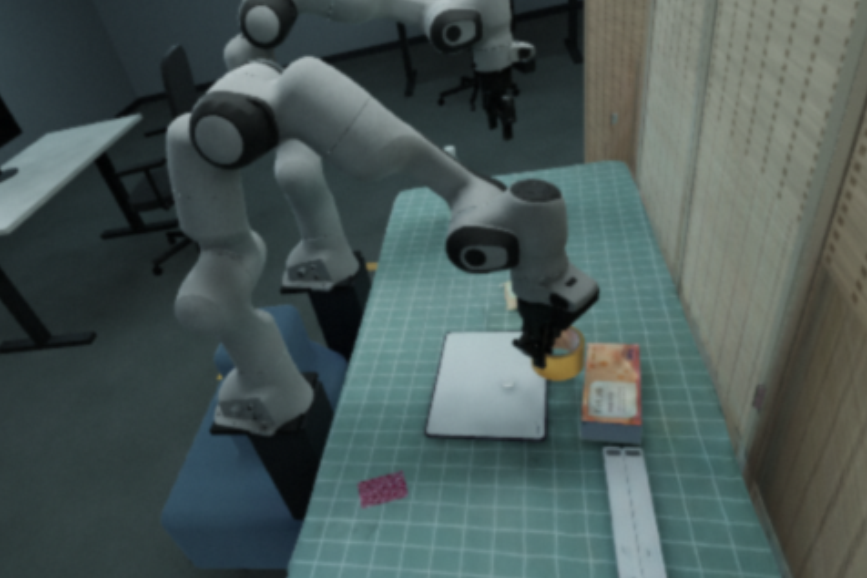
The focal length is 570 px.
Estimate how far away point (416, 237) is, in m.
1.670
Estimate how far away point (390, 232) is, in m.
1.729
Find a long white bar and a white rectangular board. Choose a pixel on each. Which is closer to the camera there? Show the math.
Long white bar: at (625, 511), depth ≈ 87.1 cm
White rectangular board: at (463, 358), depth ≈ 122.7 cm
Compare the depths: 87.1 < 122.7
Closer: long white bar
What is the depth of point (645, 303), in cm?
123.8
